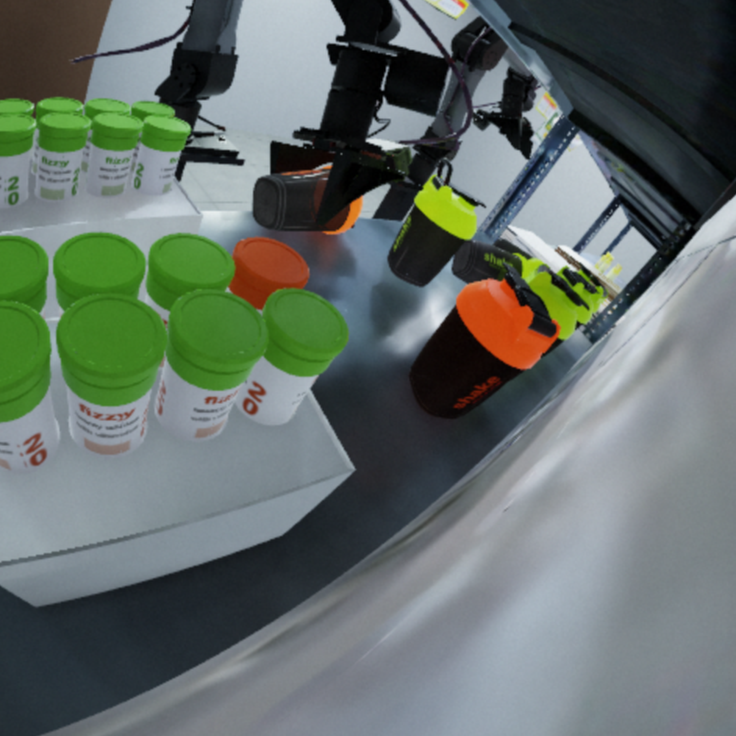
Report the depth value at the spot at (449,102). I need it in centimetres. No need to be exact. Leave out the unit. 75
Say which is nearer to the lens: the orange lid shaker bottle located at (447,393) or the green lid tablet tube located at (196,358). green lid tablet tube
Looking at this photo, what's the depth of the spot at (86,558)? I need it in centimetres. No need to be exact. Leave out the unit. 10
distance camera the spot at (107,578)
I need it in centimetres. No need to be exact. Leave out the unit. 13
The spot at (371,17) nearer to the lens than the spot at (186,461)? no
